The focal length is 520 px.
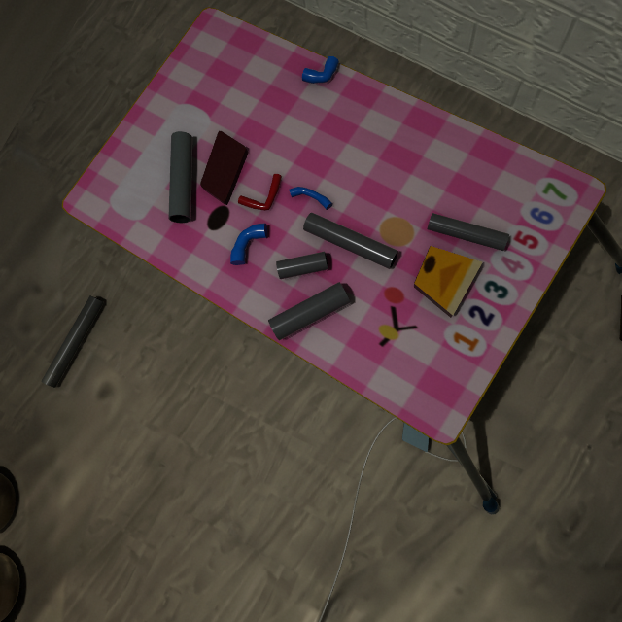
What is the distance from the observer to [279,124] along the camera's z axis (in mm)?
739

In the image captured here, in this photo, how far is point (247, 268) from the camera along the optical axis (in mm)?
699

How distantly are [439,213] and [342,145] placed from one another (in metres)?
0.17

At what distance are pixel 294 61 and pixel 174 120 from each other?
0.645ft

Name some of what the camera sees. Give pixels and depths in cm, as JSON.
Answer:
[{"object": "yellow-topped block", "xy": [439, 274], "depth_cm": 63.9}, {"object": "blue pipe elbow", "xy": [328, 68], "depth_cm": 73.0}]

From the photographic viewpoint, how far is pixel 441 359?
2.081 ft

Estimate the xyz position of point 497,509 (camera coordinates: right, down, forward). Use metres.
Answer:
(0.284, 0.303, 0.793)

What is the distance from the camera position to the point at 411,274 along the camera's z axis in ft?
2.17

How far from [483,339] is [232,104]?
48.3 centimetres

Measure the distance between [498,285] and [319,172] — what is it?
0.918ft

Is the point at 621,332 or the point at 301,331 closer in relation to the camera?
the point at 301,331

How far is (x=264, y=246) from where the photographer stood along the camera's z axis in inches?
27.64

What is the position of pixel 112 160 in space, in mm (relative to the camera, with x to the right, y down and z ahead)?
(-294, -222, 769)

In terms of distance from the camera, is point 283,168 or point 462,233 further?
point 283,168

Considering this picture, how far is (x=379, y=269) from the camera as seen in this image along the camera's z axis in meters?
0.67

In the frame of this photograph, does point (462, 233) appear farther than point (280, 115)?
No

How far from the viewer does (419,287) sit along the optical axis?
2.098 feet

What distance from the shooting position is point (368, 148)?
2.328 feet
